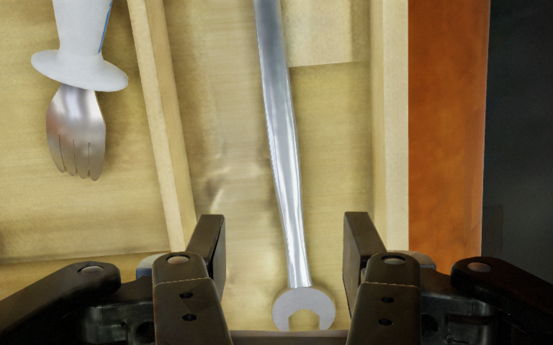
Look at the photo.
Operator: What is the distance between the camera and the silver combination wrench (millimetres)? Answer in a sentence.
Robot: That's 253 mm.
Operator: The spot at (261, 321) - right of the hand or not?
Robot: no
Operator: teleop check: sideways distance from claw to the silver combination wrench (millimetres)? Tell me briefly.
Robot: For the silver combination wrench: 2 mm to the right.
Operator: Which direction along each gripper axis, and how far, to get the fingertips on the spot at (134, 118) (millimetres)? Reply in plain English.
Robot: To get to the spot at (134, 118): 59 mm to the left, 28 mm up and 66 mm forward.
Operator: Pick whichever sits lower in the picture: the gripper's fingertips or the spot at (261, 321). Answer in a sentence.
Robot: In the picture, the spot at (261, 321) appears lower than the gripper's fingertips.
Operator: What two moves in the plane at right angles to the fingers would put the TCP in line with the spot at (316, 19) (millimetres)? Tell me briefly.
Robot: Just 11 mm to the right and 66 mm up.
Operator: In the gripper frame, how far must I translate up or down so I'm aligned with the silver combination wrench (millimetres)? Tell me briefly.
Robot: Looks like 7 mm up.
